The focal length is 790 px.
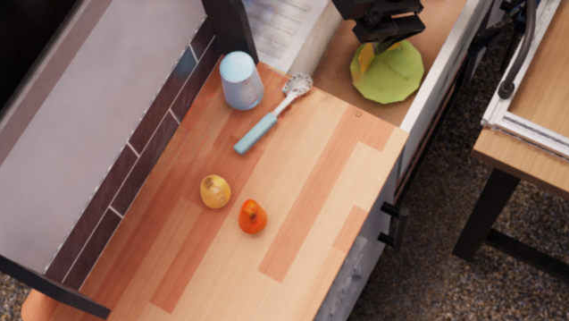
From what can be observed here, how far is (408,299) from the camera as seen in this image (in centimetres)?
135.5

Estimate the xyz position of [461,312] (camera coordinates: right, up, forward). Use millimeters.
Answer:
(300, -258, 1340)

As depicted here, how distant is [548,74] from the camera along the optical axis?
2.984ft

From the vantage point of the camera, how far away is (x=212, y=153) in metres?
0.906

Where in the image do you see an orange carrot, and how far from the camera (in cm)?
[255, 213], 82.8 cm

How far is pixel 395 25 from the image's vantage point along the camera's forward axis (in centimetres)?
87.8

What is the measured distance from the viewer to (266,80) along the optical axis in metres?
0.930

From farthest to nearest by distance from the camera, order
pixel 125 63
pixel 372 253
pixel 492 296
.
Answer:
pixel 492 296 > pixel 372 253 > pixel 125 63

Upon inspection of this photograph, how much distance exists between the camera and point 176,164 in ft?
2.969

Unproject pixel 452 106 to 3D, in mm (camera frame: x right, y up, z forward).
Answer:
(312, 100, 1467)

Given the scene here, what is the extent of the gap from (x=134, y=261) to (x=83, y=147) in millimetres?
182

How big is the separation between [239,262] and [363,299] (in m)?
0.551

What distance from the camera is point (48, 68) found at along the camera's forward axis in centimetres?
54.7

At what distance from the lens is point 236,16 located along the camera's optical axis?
32.46 inches

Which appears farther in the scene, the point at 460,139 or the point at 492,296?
the point at 460,139

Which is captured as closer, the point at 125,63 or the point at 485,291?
the point at 125,63

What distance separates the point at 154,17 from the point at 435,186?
2.615 feet

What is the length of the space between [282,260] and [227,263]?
0.199 ft
